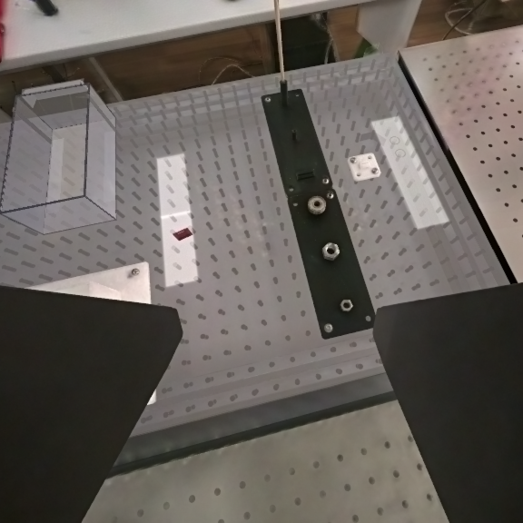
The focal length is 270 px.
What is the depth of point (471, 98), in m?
0.451
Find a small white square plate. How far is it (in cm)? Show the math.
Location: (363, 162)
Edge pixels: (350, 169), (377, 163)
Apparent size = √((377 - 350)² + (169 - 163)²) = 28 px
Actual size ≈ 4.1 cm
Distance from the camera = focal length · actual size / apparent size = 270 · 4.1 / 28 = 39.5 cm
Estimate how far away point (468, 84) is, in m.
0.461
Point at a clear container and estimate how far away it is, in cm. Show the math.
Location: (47, 154)
Edge pixels: (56, 83), (57, 232)
Apparent size = √((57 - 56)² + (232 - 83)²) = 149 px
Actual size ≈ 21.3 cm
Distance from the camera = focal length · actual size / apparent size = 270 · 21.3 / 149 = 38.6 cm
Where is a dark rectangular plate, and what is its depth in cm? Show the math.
Location: (289, 121)
Edge pixels: (272, 143), (315, 132)
Apparent size = √((315 - 272)² + (143 - 132)²) = 44 px
Actual size ≈ 7.0 cm
Distance from the camera = focal length · actual size / apparent size = 270 · 7.0 / 44 = 43.0 cm
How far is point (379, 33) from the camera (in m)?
0.753
